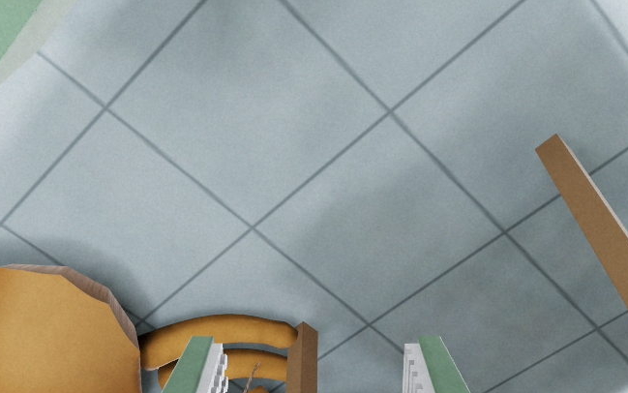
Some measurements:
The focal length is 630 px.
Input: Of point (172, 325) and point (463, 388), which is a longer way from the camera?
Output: point (172, 325)
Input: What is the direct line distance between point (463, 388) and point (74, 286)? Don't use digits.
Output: one thousand one hundred seventeen millimetres
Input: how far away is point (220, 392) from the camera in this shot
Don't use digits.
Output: one hundred twenty-six millimetres
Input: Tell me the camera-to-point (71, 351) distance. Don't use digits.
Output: one thousand one hundred twenty millimetres
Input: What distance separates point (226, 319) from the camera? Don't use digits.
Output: one thousand two hundred thirty-nine millimetres
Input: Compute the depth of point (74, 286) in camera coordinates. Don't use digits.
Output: one thousand one hundred twenty-six millimetres
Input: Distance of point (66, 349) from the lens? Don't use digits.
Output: one thousand one hundred sixteen millimetres
